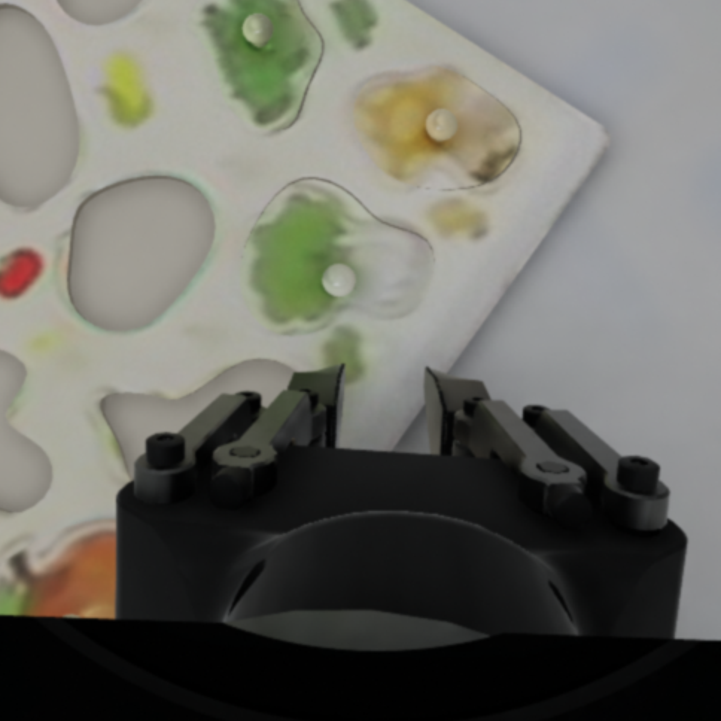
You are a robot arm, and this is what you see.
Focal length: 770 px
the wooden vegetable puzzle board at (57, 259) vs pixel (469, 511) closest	pixel (469, 511)
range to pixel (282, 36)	284 millimeters
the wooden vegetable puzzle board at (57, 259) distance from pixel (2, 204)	30 millimeters
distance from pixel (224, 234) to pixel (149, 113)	56 millimeters
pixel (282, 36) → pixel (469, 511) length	220 millimeters
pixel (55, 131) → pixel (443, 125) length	146 millimeters
